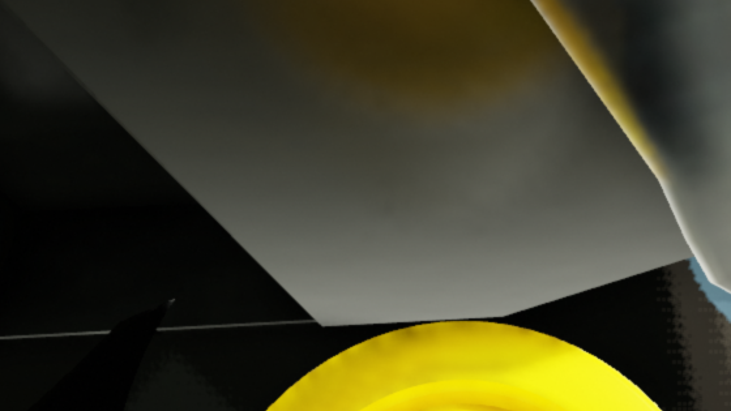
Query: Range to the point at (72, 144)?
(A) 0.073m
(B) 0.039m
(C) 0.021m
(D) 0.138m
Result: D
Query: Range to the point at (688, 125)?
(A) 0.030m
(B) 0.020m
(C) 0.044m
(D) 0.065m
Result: C
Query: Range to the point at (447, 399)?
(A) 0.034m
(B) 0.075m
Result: B
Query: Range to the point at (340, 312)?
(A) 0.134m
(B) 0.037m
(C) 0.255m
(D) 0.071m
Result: A
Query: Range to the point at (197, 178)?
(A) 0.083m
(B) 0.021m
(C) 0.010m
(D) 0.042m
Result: A
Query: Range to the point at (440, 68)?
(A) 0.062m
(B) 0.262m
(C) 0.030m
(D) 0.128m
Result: A
